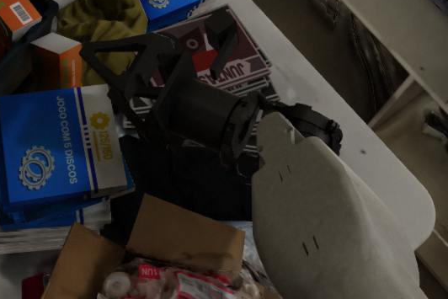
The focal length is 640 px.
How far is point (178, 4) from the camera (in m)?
0.931
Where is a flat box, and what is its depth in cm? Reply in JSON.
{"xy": [0, 239], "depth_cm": 74.5}
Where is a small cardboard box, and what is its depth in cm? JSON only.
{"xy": [178, 231], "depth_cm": 63.5}
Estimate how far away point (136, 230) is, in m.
0.628
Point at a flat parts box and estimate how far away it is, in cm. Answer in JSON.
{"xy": [61, 130], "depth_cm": 70.8}
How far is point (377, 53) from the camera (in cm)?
190.1
